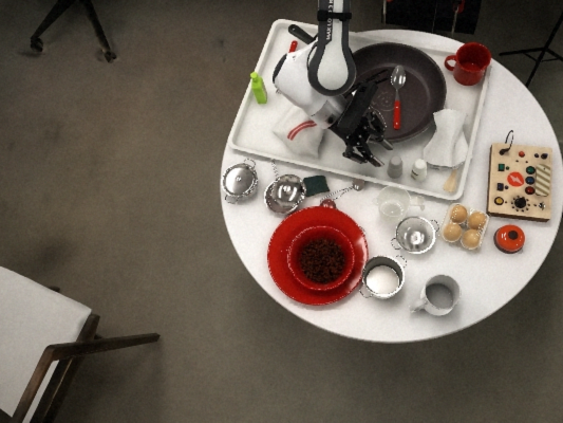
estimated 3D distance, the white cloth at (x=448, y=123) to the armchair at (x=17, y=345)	5.1ft
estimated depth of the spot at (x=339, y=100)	3.8ft
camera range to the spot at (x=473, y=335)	6.1ft
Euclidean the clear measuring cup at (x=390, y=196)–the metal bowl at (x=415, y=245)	0.5ft
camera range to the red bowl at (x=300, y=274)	4.1ft
